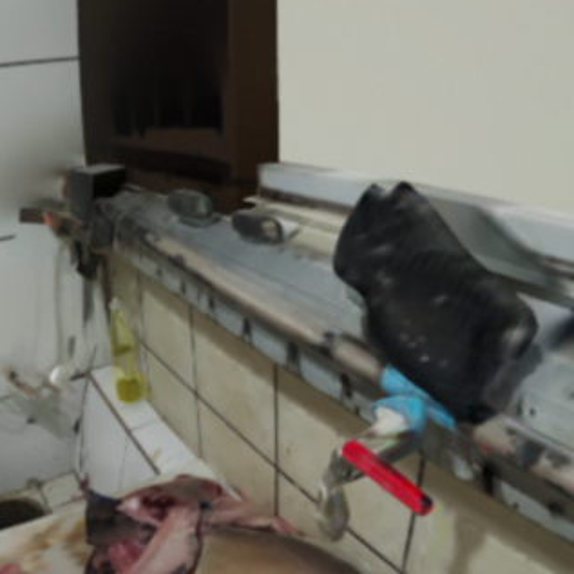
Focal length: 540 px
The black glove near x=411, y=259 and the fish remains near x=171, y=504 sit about 61.8 cm from each other.
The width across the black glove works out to 9.1 cm.
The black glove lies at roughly 35.7 cm from the camera.
